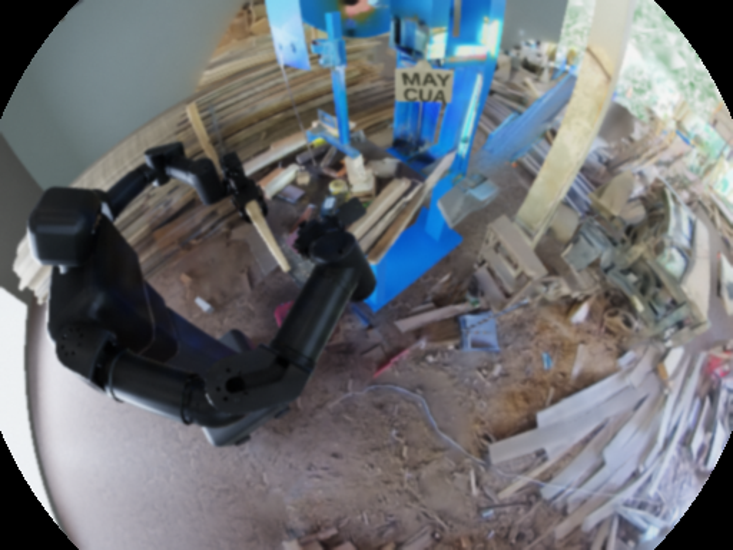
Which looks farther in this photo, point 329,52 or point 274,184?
point 274,184

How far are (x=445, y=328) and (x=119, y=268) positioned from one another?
1.476 metres

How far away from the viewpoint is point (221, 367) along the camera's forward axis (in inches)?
11.69

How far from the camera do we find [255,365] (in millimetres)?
307

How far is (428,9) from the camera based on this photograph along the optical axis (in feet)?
1.488

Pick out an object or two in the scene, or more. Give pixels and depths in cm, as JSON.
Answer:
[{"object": "blue band saw machine", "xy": [415, 111], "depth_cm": 112.1}, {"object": "pale wood block", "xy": [354, 174], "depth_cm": 89.4}, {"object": "pale yellow stick", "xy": [254, 212], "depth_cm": 88.5}]

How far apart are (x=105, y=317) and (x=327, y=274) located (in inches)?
16.73

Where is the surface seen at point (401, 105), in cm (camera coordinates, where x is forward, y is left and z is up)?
(109.6, -16.2, 78.5)

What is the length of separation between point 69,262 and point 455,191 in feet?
4.738

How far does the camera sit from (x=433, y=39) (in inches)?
21.02

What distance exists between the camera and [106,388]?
26.0 cm

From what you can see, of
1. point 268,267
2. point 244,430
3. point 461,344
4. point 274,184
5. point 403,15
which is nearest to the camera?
point 403,15

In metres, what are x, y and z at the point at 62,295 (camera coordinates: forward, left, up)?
(0.284, 0.574, -0.039)

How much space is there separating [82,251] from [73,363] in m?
0.200

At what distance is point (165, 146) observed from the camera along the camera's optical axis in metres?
0.637

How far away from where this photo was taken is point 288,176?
3.295ft

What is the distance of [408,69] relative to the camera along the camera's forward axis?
59.2 centimetres

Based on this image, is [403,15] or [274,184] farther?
[274,184]
